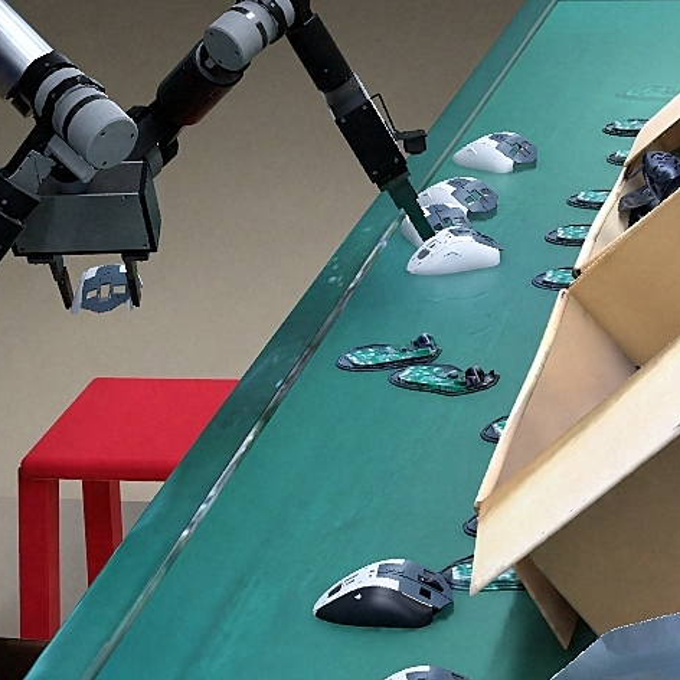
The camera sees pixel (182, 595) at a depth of 2.5 m.
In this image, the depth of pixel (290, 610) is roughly 2.5 m.
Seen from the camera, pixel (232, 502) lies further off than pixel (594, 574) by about 0.4 m.
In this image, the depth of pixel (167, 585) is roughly 2.5 m.
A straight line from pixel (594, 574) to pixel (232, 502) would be 0.5 m long.
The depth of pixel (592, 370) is 2.7 m.
